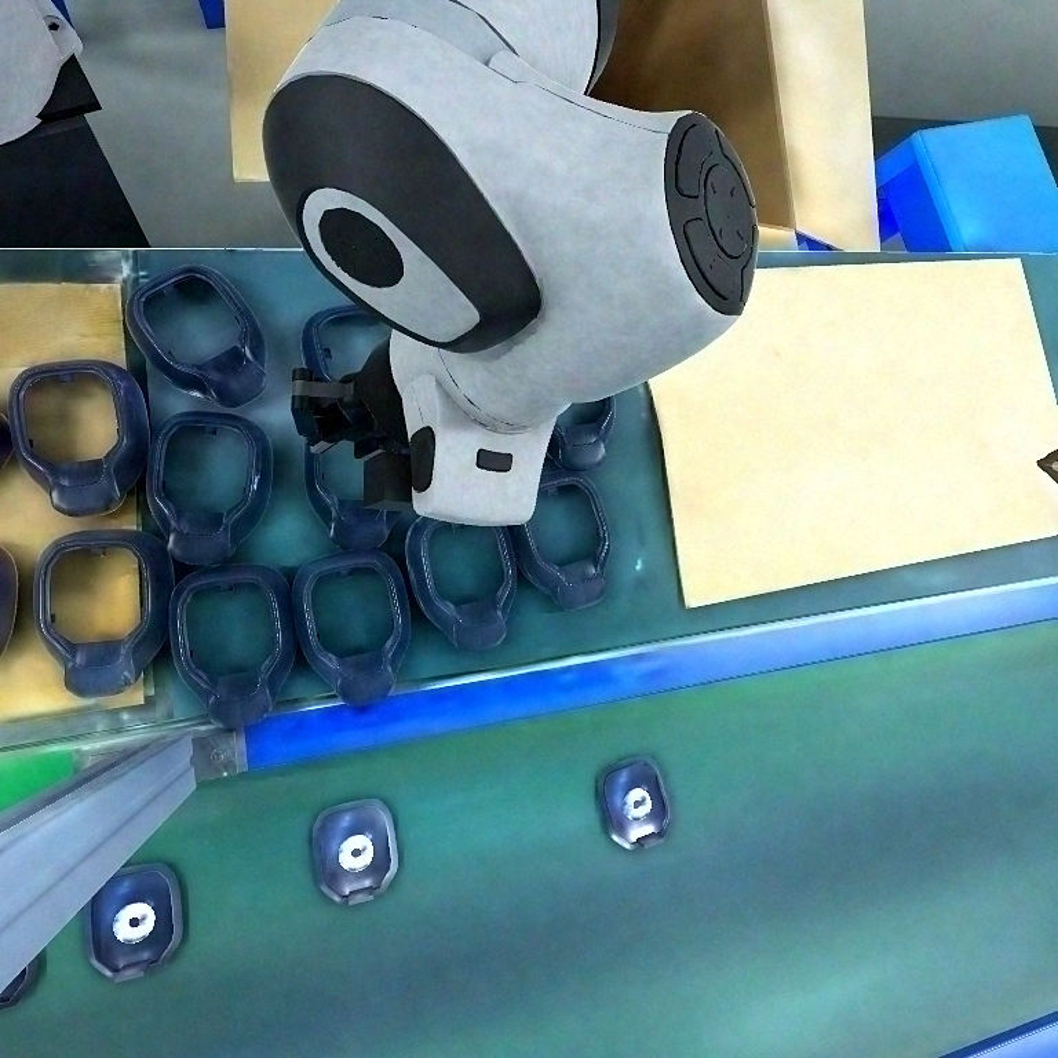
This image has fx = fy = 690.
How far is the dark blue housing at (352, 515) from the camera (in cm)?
55.6
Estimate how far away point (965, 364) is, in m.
0.76
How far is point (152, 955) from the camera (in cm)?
49.8
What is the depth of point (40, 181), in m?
0.60
